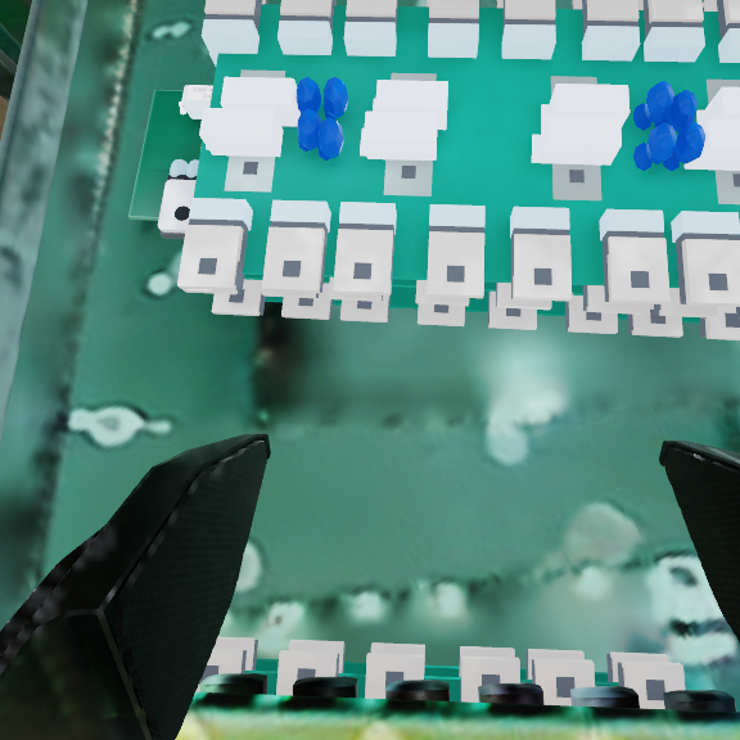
Prompt: In the gripper's frame of reference, is the spot at [643, 139] up or down from the jaws' axis, and how much, in cm?
Response: 6.1 up

Prompt: What is the remaining forward travel for the fingers to reach the spot at [361, 73], in cm? Just the number.
Response: 8.1

Prompt: How far left or right of the fingertips is the spot at [643, 139], in cm?
Response: 5.2 to the right

Prompt: Is the spot at [519, 109] less than 30 centimetres from the gripper's fingertips? Reply YES or NO.
Response: YES

Prompt: To aim at the spot at [361, 73], where should the TCP go, across and up or down, in cm?
Response: 2.9 to the left, then 7.9 up

Prompt: How much further along its pointing direction must the tool tip go to reach the level of the spot at [643, 139], in cm? Just the number.
Response: 6.6

